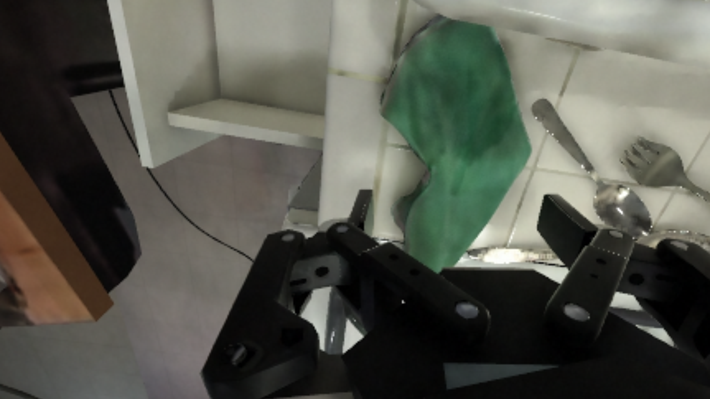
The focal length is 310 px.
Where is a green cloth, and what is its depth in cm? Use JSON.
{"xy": [460, 136], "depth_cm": 18.5}
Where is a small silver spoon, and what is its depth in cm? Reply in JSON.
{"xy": [608, 200], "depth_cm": 23.8}
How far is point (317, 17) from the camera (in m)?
0.341
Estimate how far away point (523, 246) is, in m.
0.259
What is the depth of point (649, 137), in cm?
21.7
